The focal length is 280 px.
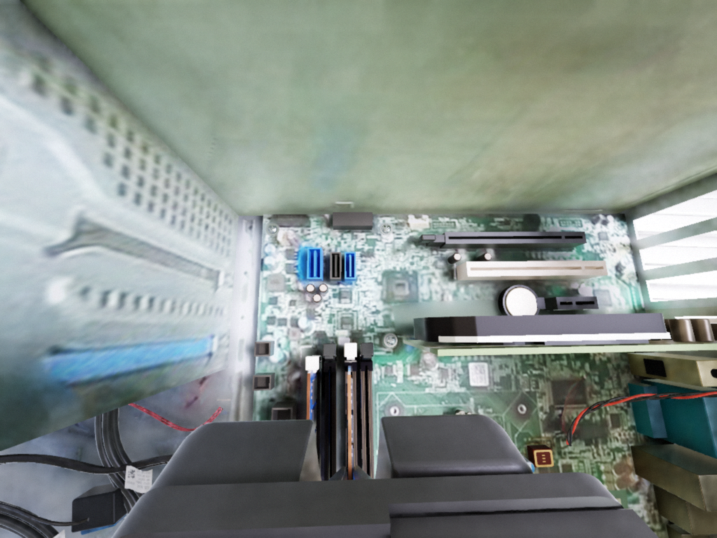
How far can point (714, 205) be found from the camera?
21.4 cm

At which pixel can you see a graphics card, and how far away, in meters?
(649, 326), 0.104 meters

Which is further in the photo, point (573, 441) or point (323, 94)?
point (573, 441)

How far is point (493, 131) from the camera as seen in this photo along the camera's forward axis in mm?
109

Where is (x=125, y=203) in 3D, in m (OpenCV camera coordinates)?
(-0.078, -0.022, 0.092)

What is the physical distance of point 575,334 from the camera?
10.2 centimetres

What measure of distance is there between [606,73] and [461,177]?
0.211 feet

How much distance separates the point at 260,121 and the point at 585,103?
115 millimetres

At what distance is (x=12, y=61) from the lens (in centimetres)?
6.1

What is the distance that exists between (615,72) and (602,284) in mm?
143

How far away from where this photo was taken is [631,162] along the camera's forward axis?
13.2 centimetres

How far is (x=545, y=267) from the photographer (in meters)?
0.166

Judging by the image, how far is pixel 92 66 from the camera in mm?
79

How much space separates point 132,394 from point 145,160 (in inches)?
3.26

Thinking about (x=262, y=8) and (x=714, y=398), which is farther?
(x=714, y=398)

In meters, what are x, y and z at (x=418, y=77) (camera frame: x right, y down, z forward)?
(0.018, -0.058, 0.084)

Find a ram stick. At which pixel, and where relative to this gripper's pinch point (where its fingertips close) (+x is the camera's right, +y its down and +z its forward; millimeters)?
(350,451), offset (1, -24, -20)

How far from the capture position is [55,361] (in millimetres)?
70

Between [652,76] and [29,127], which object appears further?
[652,76]
